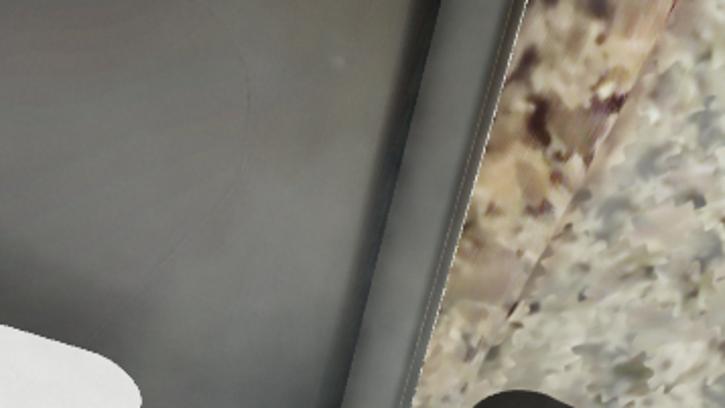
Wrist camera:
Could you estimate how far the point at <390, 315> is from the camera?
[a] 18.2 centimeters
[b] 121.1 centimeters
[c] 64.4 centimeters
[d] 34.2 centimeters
[a] 18.2 centimeters
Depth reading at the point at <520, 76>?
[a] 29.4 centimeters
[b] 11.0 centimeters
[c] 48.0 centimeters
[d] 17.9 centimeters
[d] 17.9 centimeters
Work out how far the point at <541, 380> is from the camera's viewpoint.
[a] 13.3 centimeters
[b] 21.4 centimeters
[b] 21.4 centimeters
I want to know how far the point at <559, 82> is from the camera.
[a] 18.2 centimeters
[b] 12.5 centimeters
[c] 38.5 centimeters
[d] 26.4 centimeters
[a] 18.2 centimeters
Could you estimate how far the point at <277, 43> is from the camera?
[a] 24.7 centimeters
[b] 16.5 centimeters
[b] 16.5 centimeters
